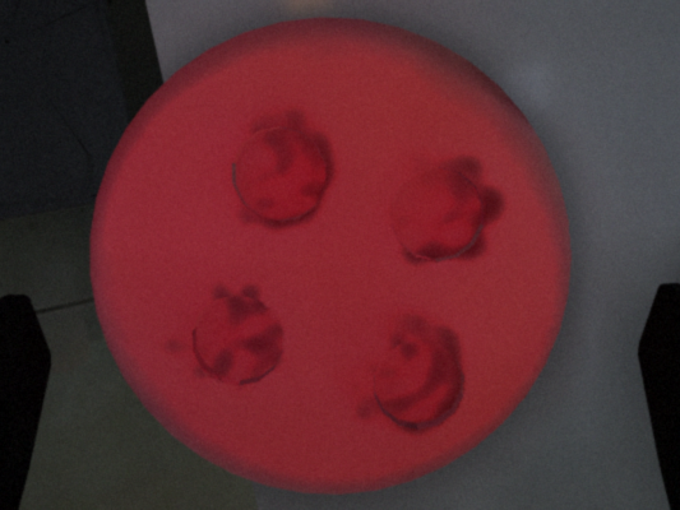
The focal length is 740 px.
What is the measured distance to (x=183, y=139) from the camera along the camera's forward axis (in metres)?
0.12

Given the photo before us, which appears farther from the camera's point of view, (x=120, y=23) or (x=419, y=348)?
(x=120, y=23)

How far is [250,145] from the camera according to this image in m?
0.12

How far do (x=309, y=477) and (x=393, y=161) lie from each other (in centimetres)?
5.4

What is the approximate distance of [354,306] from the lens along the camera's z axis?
121 mm

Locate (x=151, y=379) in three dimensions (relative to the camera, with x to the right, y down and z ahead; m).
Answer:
(-0.031, 0.020, 0.123)

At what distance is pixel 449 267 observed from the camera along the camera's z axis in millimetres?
120

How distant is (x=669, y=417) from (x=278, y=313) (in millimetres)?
60

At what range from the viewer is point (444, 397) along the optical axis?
126 mm

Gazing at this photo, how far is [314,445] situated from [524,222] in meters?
0.05

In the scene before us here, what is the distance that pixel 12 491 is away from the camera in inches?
4.04

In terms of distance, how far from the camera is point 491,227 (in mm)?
119

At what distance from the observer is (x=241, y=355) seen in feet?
0.41

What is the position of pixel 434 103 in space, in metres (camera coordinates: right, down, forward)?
(0.015, -0.024, 0.117)

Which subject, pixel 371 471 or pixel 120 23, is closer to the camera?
pixel 371 471

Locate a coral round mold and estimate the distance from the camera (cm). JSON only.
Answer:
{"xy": [283, 274], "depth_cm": 12.0}

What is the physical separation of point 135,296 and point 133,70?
1.945ft
